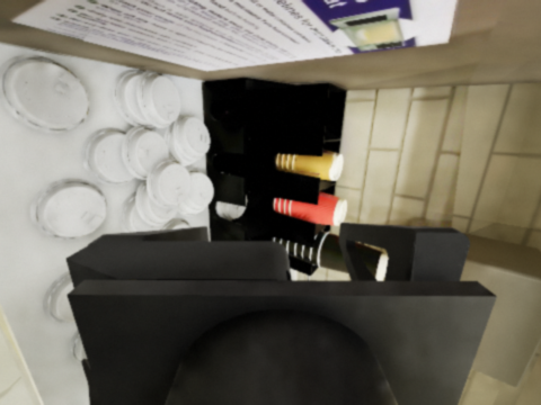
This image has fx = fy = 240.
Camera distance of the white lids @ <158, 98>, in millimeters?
364mm.

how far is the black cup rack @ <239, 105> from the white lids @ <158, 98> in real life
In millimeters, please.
222mm.

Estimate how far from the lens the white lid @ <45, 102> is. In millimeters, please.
272mm.

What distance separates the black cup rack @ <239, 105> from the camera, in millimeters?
551mm.

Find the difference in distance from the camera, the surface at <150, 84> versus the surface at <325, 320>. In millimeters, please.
291mm.

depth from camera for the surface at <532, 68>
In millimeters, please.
306mm.

